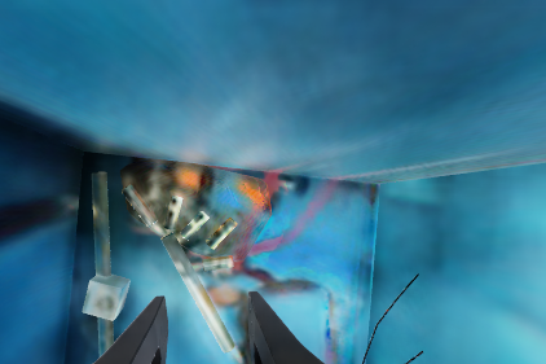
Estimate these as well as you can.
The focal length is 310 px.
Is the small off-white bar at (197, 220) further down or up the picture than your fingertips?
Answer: up
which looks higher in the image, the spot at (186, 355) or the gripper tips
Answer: the gripper tips
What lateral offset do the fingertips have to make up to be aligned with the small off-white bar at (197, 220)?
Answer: 0.003 metres to the left
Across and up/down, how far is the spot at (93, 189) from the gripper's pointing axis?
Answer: 0.038 metres to the left and 0.034 metres up
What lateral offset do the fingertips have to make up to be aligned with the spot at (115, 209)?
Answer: 0.032 metres to the left
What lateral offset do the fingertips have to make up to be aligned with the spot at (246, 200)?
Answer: 0.015 metres to the right
